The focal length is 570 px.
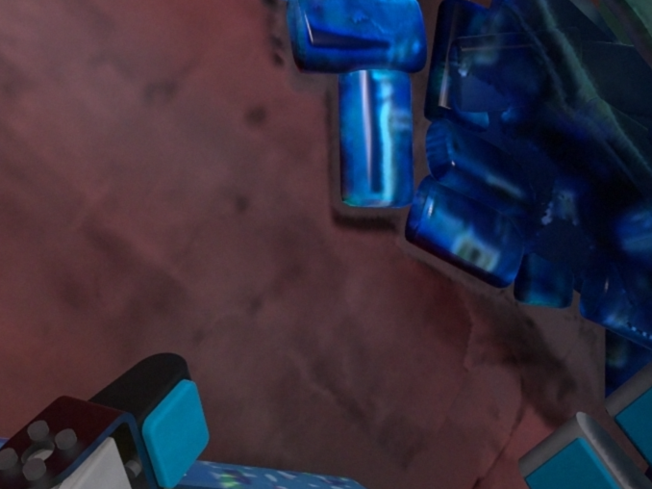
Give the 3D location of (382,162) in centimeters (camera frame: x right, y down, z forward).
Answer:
(2.5, -3.6, 25.1)

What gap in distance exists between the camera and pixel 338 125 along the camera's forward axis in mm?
256

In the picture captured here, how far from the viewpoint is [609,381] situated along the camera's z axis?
31.9 cm

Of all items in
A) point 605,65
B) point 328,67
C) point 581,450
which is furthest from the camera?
point 605,65

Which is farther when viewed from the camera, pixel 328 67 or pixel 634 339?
pixel 634 339

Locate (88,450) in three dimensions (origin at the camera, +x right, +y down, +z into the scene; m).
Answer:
(-0.048, 0.042, 0.115)

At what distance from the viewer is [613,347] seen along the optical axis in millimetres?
319

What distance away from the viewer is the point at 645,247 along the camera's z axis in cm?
29.1

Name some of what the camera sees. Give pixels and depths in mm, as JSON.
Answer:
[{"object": "glossy blue block", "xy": [372, 111], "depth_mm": 250}]

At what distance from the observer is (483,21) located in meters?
0.281

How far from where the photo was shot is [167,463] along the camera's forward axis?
13.5 cm

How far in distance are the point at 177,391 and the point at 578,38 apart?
0.797 ft

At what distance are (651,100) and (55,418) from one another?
0.284m

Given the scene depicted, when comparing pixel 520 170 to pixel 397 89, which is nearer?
pixel 397 89

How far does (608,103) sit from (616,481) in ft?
0.614

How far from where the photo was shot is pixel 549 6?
268mm

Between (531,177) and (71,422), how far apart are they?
0.237 metres

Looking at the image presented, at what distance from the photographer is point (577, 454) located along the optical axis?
0.520 ft
